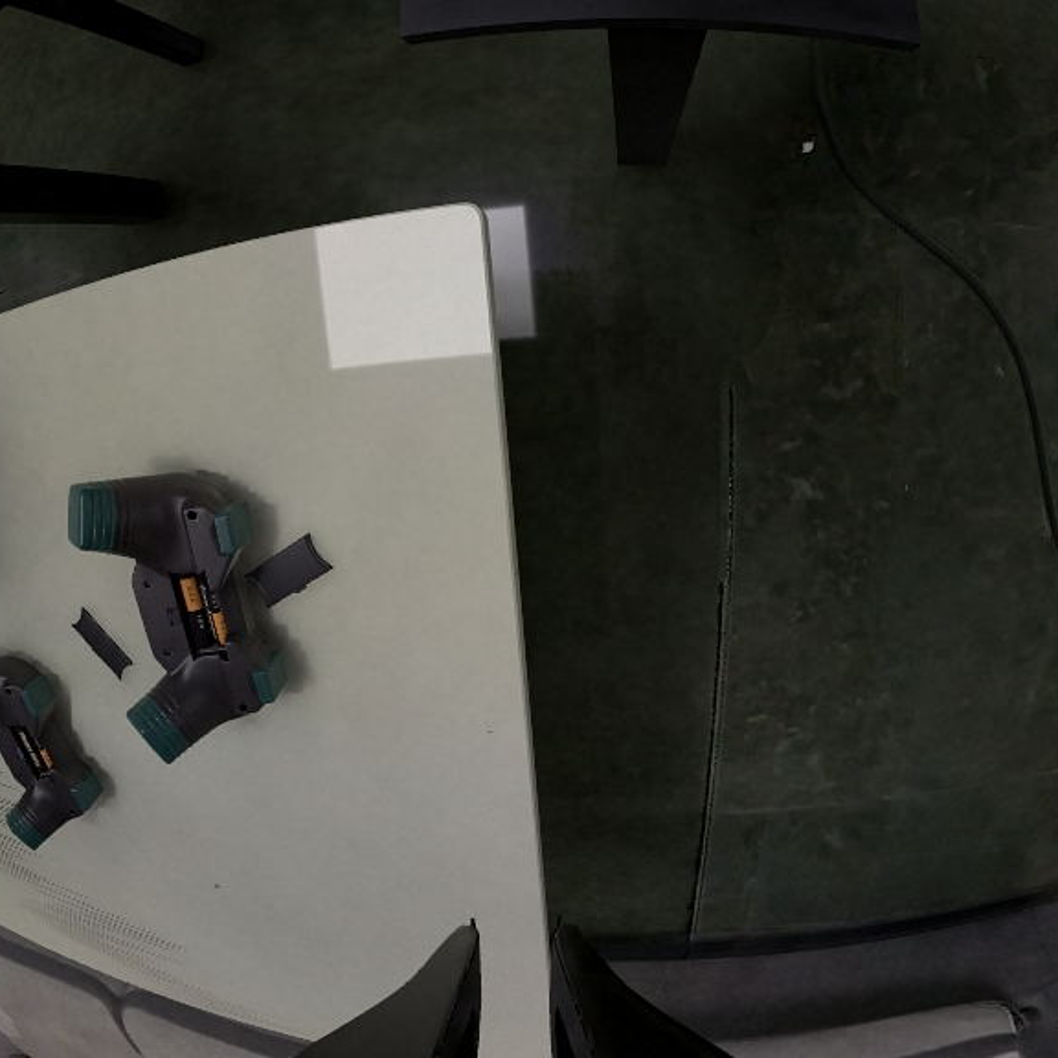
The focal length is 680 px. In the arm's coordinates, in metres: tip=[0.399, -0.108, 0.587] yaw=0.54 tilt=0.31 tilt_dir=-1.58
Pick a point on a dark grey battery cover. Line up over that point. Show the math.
Dark grey battery cover: pixel (116, 665)
Spot straight below the gripper: (611, 400)
Error right in the image ≈ -0.298 m
Error up in the image ≈ -0.101 m
Image right, in the arm's axes = (cos(yaw), sin(yaw)) = (cos(0.54), sin(0.54)) = (0.858, 0.514)
Image up, in the arm's axes = (-sin(yaw), cos(yaw)) = (-0.514, 0.858)
Move = error right × image right + error up × image up = -0.298 × (0.858, 0.514) + (-0.101) × (-0.514, 0.858) = (-0.204, -0.240) m
Target = tip + move = (0.399, -0.108) + (-0.204, -0.240) = (0.195, -0.348) m
Length of the move = √((-0.204)² + (-0.240)²) = 0.315 m
Lined up before moving (within 0.02 m)? 0.315 ≥ 0.02, so no
